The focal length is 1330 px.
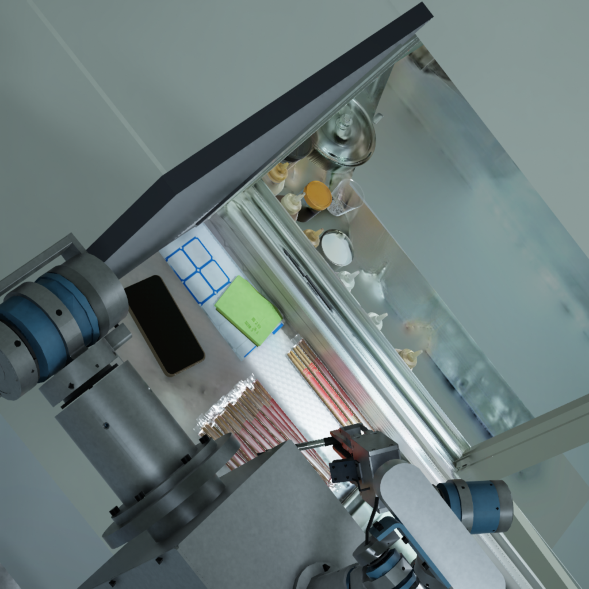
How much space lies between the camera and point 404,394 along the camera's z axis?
83.64 inches

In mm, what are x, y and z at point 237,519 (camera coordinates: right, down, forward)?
(-55, 214, 1265)

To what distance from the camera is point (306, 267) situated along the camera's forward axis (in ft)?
6.929

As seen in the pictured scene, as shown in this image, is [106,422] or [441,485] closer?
[106,422]

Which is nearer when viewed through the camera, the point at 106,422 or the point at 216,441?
the point at 106,422

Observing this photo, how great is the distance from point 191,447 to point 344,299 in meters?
0.827

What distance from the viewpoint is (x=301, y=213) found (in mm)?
2364

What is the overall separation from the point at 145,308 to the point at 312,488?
717mm

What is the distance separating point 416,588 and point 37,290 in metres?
0.467

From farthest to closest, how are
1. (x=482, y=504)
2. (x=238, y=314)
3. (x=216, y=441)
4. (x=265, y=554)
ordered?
(x=238, y=314) > (x=482, y=504) > (x=216, y=441) > (x=265, y=554)

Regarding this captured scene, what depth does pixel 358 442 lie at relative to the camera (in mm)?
1671

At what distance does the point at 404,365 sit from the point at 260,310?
0.251m

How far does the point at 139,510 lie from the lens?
1.289 m

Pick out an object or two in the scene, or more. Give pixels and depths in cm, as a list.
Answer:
- metal window track (335, 311): 210.1 cm
- label sheet (194, 248): 207.6 cm
- chopstick packet (317, 373): 210.8 cm
- black phone (144, 311): 197.6 cm

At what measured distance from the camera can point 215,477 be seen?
1340mm

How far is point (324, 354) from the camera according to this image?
211.5 cm

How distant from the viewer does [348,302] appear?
2.129 metres

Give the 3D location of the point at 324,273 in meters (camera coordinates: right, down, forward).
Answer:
(0.048, -0.034, 2.125)
